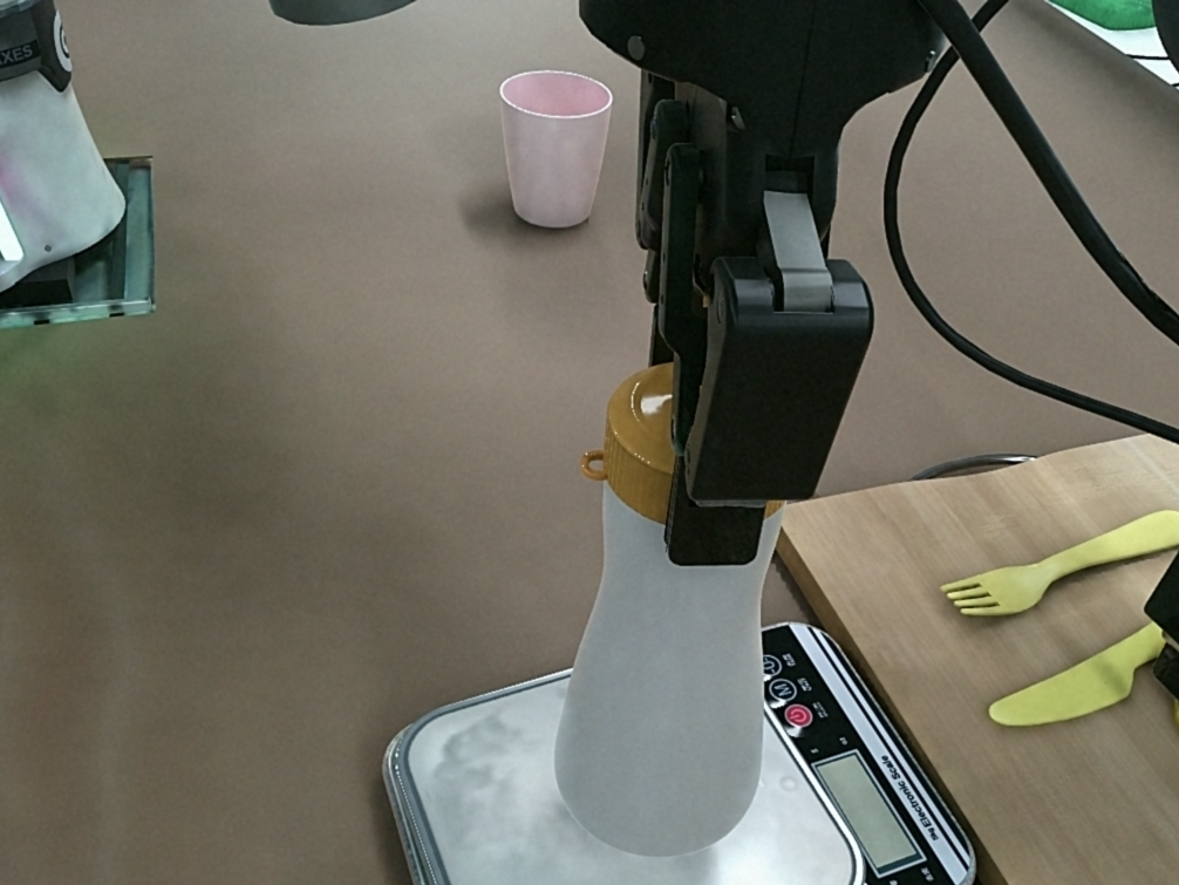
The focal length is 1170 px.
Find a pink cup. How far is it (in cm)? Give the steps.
Location: (563, 131)
Opposite edges: (556, 71), (556, 227)
Size in the image = 227 − 71 = 156 px
True size ≈ 10.7 cm
Depth = focal length × true size ÷ size in the image = 1170 × 10.7 ÷ 156 = 80.2 cm
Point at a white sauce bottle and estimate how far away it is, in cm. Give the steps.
Location: (656, 707)
Opposite edges: (574, 662), (764, 685)
Size in the image = √((764 − 574)² + (685 − 662)²) = 191 px
True size ≈ 5.9 cm
Depth = focal length × true size ÷ size in the image = 1170 × 5.9 ÷ 191 = 36.1 cm
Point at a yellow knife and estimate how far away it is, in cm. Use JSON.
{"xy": [1115, 673], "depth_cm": 52.7}
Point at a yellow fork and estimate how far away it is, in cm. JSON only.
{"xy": [1021, 594], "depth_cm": 56.1}
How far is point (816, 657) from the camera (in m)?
0.52
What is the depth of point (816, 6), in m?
0.20
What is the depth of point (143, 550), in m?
0.55
